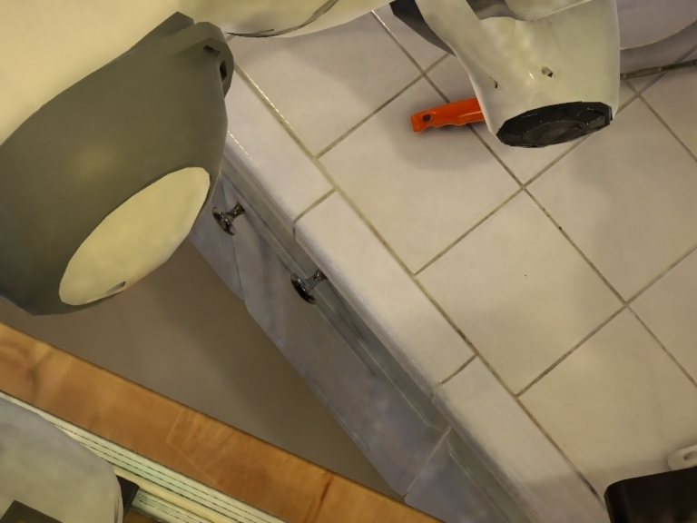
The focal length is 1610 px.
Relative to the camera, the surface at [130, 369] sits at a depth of 2.048 metres.
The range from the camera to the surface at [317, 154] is 1.165 metres.
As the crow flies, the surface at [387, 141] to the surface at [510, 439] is 0.232 metres.
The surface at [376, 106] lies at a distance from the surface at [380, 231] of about 0.094 metres.
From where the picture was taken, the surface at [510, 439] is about 1.120 metres away.
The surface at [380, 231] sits 1.152 metres from the camera.
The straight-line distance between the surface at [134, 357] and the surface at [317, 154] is 0.942 metres.
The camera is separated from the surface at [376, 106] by 1.174 metres.
